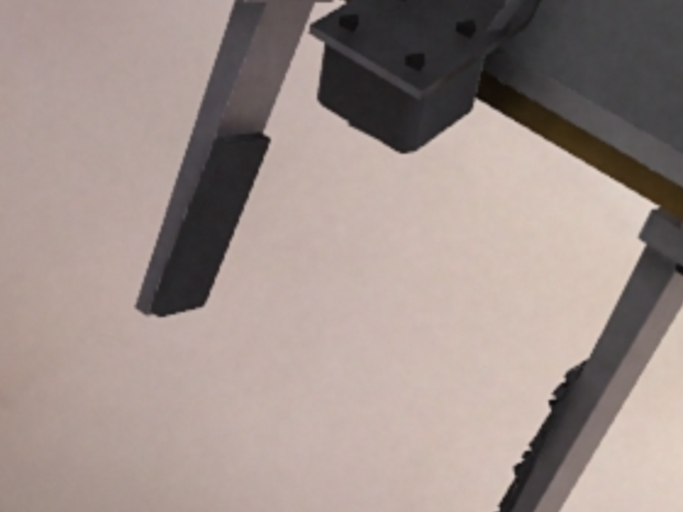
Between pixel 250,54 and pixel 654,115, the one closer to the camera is pixel 654,115.
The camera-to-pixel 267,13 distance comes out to 403 mm.
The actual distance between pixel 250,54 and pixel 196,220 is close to 41 mm.
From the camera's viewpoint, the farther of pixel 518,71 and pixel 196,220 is pixel 196,220.
